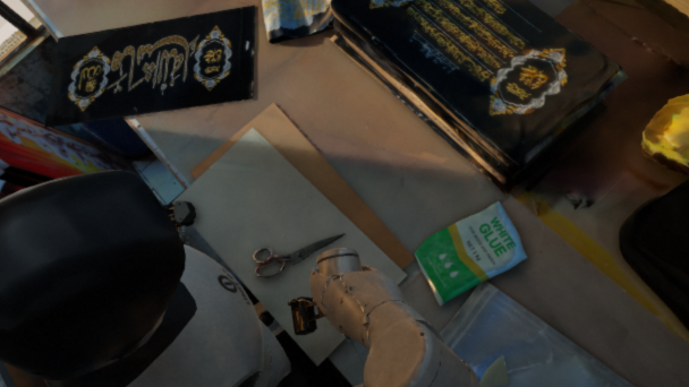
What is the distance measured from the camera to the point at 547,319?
113.8 centimetres

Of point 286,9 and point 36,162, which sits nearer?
point 286,9

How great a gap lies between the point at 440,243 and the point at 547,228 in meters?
0.23

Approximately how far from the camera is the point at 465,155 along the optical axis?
4.217ft

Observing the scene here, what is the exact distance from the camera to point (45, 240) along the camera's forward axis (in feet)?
1.60

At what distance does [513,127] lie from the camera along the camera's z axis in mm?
1126

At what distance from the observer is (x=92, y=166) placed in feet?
7.03

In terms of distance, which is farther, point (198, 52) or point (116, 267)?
point (198, 52)

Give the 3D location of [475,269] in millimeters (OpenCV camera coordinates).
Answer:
(270, 158, 1170)

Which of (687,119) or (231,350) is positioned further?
(687,119)

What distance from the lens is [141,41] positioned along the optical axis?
1604mm

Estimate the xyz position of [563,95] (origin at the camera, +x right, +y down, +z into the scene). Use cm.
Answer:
(43.4, -19.4, 112.7)

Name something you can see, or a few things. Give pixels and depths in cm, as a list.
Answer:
- flat board (350, 203): 131.0 cm
- thick black rectangular slab (495, 96): 115.6 cm
- flat ornamental rectangle (88, 83): 159.4 cm
- white green glue packet (465, 251): 120.1 cm

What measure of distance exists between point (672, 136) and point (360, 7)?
703 mm

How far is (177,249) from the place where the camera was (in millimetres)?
552

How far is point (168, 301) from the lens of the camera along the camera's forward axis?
0.57 meters

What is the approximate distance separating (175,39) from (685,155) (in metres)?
1.27

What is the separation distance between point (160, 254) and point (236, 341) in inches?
11.51
